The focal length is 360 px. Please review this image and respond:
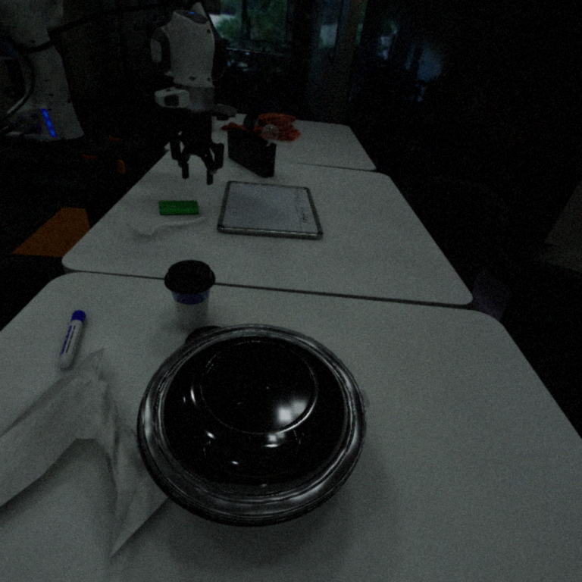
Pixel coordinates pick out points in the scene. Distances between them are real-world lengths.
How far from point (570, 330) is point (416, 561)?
0.73 metres

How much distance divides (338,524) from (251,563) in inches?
4.01

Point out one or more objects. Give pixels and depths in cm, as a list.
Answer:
- black utensil holder (258,158): 127.9 cm
- black bowl (157,483): 33.4 cm
- white crumpled sheet (38,428): 41.4 cm
- white board (248,206): 105.4 cm
- clear spoon (139,230): 87.1 cm
- green board eraser (188,208): 97.8 cm

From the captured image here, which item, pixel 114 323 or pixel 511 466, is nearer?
pixel 511 466

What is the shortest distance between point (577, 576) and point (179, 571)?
425 millimetres

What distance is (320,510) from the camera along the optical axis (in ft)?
1.35

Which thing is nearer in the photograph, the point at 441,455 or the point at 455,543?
the point at 455,543

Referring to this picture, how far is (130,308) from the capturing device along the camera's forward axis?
2.143 feet

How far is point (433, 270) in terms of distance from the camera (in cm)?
89.8

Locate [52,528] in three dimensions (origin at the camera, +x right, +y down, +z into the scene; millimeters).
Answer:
(-248, 247, 370)

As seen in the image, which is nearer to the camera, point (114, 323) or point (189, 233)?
point (114, 323)

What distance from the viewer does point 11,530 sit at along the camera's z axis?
36.5 cm

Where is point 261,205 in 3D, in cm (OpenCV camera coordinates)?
(-9.0, -25.6, 106.9)

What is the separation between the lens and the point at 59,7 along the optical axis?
1002 millimetres

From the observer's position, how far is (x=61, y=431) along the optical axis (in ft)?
1.36

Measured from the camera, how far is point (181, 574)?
35.2 cm

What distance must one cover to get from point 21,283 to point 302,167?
1.33 metres

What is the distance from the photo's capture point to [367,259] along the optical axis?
2.959ft
